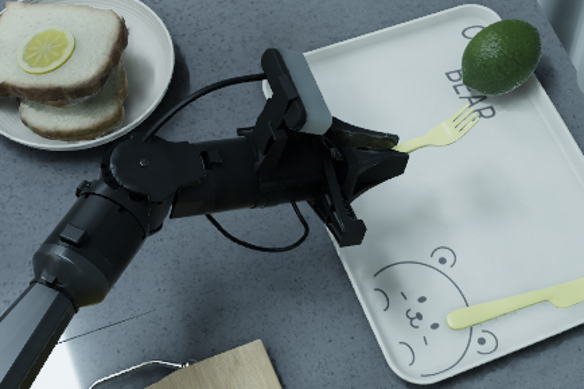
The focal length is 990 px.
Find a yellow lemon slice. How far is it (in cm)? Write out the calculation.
Location: (58, 49)
Endpoints: (20, 67), (72, 32)
Apparent size = √((72 - 20)² + (67 - 32)²) = 63 px
True size ≈ 5.8 cm
Distance = focal length · true size / apparent size = 990 · 5.8 / 63 = 91.1 cm
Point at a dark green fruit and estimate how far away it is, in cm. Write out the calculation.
Location: (487, 65)
Endpoints: (461, 57), (540, 57)
Apparent size = 540 - 461 = 79 px
True size ≈ 7.7 cm
Distance = focal length · true size / apparent size = 990 · 7.7 / 79 = 96.5 cm
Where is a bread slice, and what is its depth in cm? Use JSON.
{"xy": [101, 57], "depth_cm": 91.1}
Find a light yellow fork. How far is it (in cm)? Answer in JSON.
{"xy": [439, 133], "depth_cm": 86.5}
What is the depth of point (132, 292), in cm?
88.5
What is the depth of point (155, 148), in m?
0.734
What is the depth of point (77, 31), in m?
0.933
